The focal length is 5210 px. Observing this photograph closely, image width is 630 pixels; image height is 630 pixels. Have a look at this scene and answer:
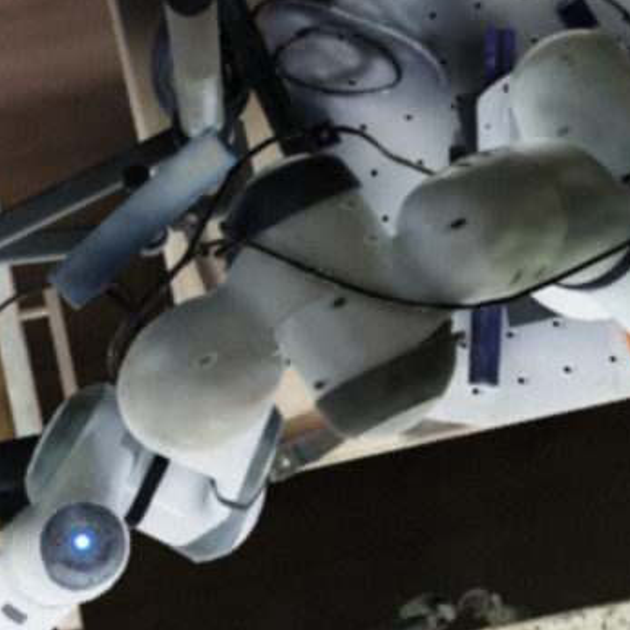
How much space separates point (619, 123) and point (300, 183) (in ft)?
1.08

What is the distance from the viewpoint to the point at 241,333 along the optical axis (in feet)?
12.63

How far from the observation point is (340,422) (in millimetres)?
3829

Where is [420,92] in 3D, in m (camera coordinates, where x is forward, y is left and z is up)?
(4.460, -0.091, 0.191)

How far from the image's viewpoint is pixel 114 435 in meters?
4.14

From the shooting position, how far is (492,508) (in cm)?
528.1

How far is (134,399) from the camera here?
3927 millimetres

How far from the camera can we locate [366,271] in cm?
381.5

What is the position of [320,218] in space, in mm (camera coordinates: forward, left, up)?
(3819, -4, 71)

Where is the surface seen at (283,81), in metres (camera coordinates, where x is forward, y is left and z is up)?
(4.459, 0.027, 0.200)

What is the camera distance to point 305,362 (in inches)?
150.78

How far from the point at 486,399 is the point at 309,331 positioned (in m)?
0.64

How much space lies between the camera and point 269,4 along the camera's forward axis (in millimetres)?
4477

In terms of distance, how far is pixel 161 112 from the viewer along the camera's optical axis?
446.6cm
